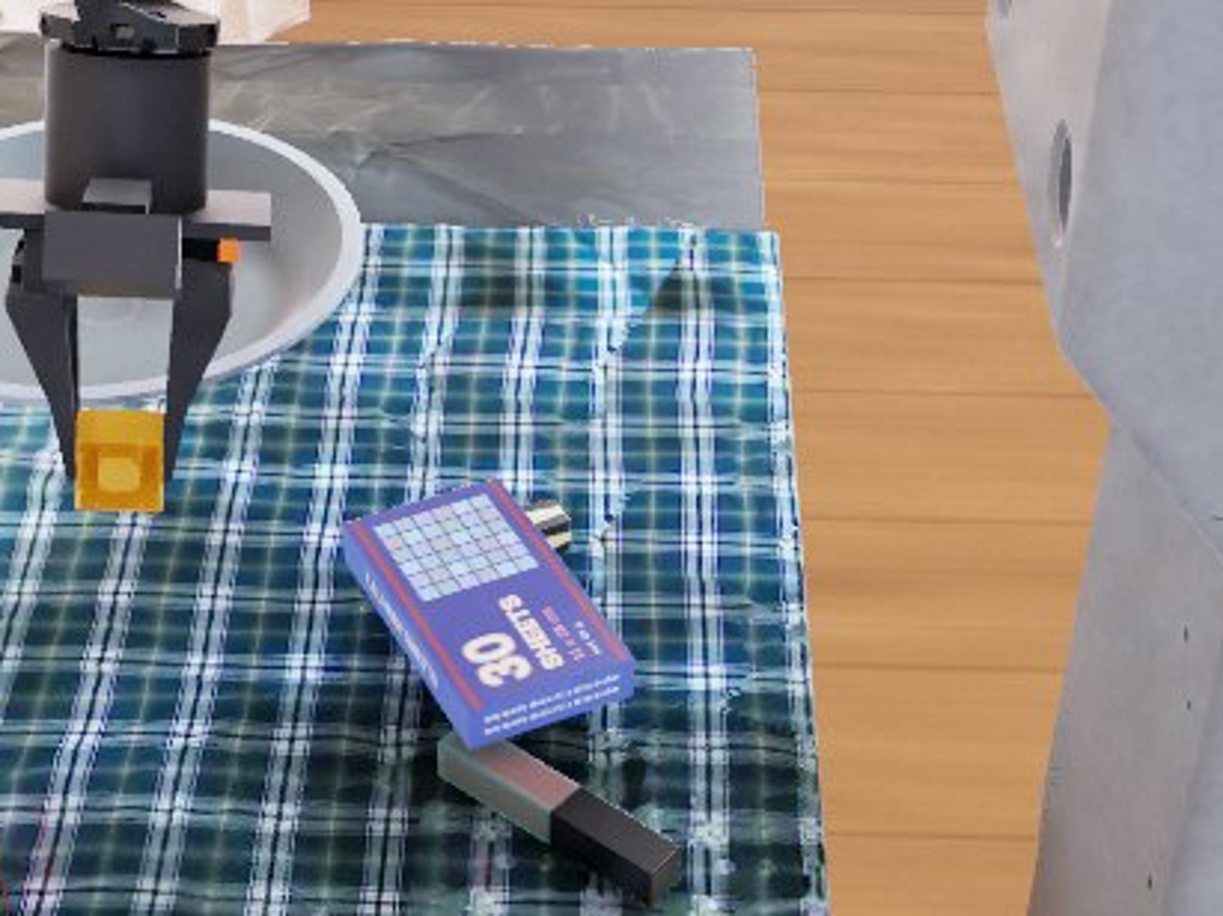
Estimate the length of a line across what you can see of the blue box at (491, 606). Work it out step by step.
Physical span ~ 7.0 cm
Edge pixels: (411, 659), (562, 560)
Span in pixels = sqrt((562 - 411)**2 + (659 - 560)**2) = 181 px
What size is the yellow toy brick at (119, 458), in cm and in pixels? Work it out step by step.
Physical span ~ 3.7 cm
Edge pixels: (119, 410), (119, 510)
Span in pixels = 510 - 410 = 100 px
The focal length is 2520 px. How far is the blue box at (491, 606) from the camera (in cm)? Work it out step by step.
Depth = focal length * physical span / span in pixels = 2520 * 7.0 / 181 = 97.5 cm
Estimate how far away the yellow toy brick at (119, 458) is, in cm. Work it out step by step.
Depth = focal length * physical span / span in pixels = 2520 * 3.7 / 100 = 93.2 cm
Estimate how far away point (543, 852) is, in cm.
88.5
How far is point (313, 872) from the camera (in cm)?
87.7
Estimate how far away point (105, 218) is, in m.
0.795
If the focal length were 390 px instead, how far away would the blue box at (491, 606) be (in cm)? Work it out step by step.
Depth = focal length * physical span / span in pixels = 390 * 7.0 / 181 = 15.1 cm
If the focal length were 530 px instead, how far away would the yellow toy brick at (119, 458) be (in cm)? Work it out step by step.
Depth = focal length * physical span / span in pixels = 530 * 3.7 / 100 = 19.6 cm
